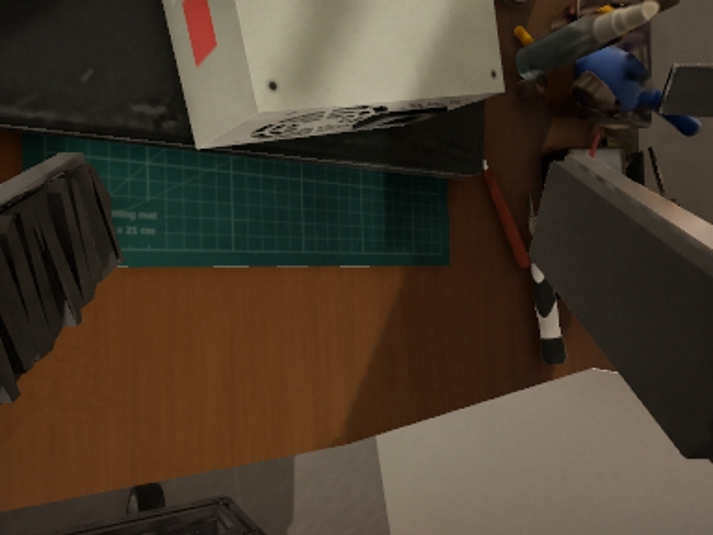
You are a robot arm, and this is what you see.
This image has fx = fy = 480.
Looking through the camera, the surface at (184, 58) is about 24.5 centimeters away.
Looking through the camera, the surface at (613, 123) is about 53.9 centimeters away.
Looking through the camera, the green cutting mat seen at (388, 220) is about 37.0 centimeters away.
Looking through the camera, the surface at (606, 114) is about 49.9 centimeters away.
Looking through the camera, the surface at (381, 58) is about 22.7 centimeters away.
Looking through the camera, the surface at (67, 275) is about 6.9 centimeters away.
